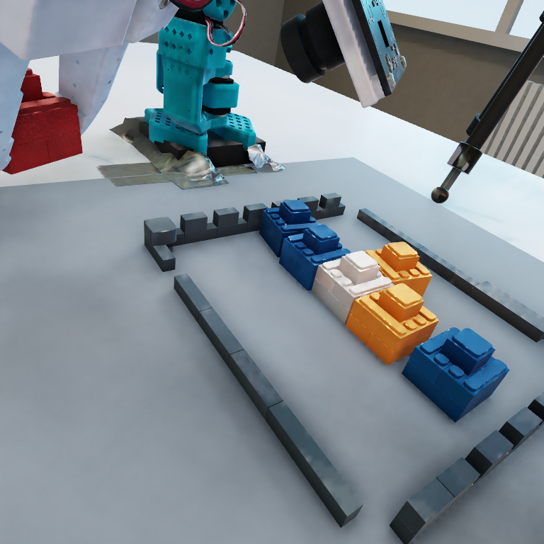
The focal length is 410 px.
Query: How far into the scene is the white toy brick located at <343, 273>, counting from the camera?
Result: 0.231 m.
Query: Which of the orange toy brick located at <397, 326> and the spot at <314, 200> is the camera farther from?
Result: The spot at <314, 200>.
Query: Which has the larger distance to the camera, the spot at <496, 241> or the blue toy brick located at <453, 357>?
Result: The spot at <496, 241>.
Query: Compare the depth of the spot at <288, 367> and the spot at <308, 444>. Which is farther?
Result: The spot at <288, 367>.
